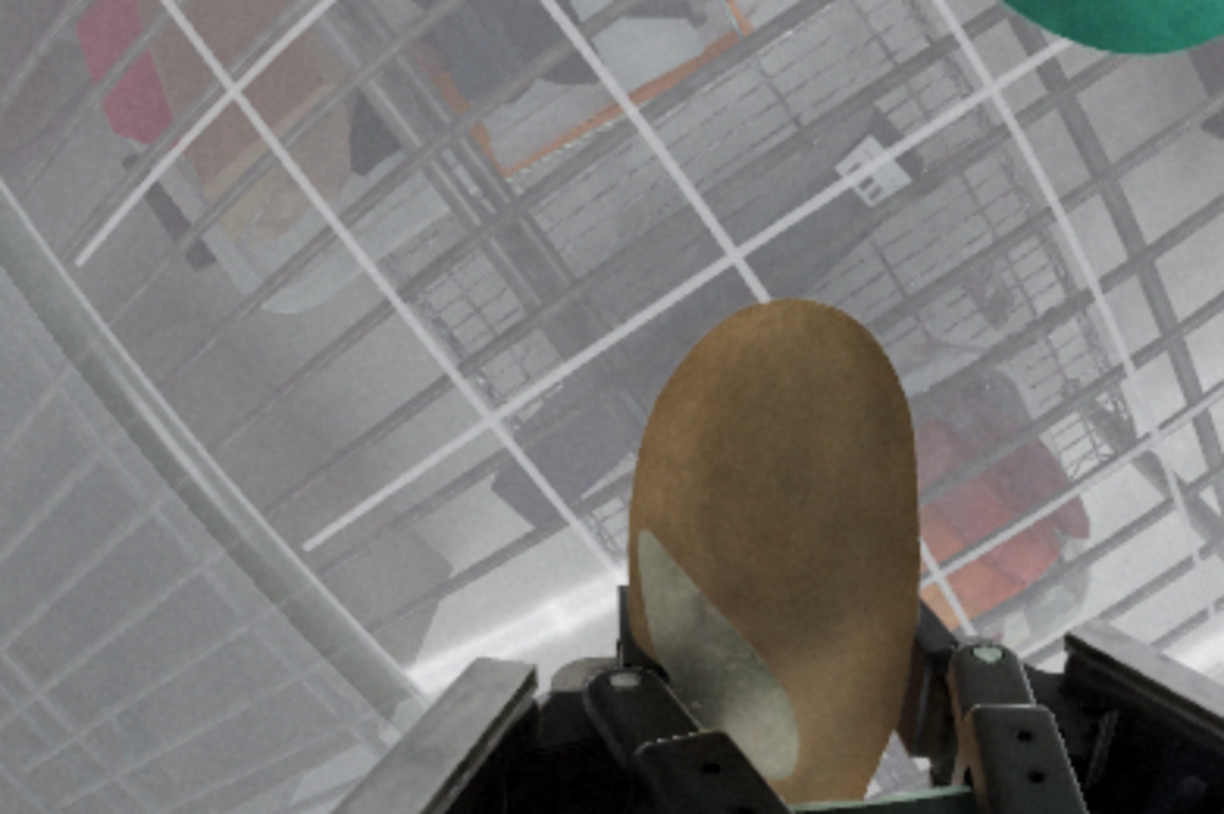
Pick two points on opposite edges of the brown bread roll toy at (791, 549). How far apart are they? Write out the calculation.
Real size ≈ 4.8 cm
Edge pixels: (626, 549), (922, 549)
Size in the image = 922 − 626 = 296 px
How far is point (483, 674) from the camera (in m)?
0.118
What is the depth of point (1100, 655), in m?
0.111
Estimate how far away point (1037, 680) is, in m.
0.121
